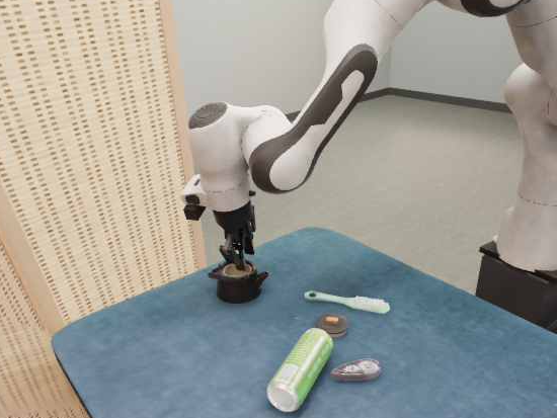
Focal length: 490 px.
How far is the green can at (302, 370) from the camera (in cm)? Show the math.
True size ≈ 5.3 cm
Endpoints: (285, 359), (315, 379)
Size in pixels = √((315 - 285)² + (379 - 359)²) = 36 px
Depth = focal length · true size / size in pixels = 490 · 5.3 / 36 = 72.1 cm
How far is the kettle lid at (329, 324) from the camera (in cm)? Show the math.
True size ≈ 5.7 cm
Endpoints: (315, 324), (348, 324)
Size in pixels = 348 - 315 = 33 px
Depth = focal length · true size / size in pixels = 490 · 5.7 / 33 = 84.6 cm
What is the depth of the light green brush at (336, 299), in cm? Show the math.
True size ≈ 16.6 cm
Endpoints: (303, 295), (389, 307)
Size in pixels = √((389 - 303)² + (307 - 295)²) = 87 px
Depth = focal length · true size / size in pixels = 490 · 16.6 / 87 = 93.5 cm
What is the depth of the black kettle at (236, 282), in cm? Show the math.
True size ≈ 10.5 cm
Endpoints: (215, 285), (266, 278)
Size in pixels = √((266 - 215)² + (285 - 278)²) = 51 px
Depth = focal length · true size / size in pixels = 490 · 10.5 / 51 = 100.9 cm
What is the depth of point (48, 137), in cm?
125.3
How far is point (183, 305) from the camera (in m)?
0.994
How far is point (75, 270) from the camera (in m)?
1.434
